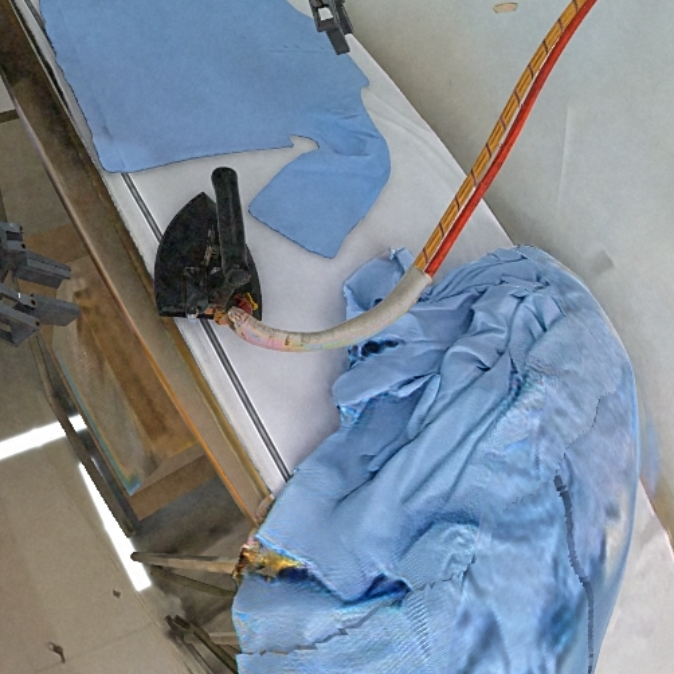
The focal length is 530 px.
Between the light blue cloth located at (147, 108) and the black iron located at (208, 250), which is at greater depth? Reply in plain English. The light blue cloth sits farther back.
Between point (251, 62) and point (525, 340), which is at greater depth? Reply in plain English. Point (251, 62) sits farther back.
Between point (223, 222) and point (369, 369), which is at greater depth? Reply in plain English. Point (369, 369) sits farther back.
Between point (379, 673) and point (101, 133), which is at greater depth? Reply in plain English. Point (101, 133) sits farther back.
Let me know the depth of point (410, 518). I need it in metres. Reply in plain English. 0.546 m, roughly.
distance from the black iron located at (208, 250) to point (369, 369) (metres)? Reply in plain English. Approximately 0.250 m.
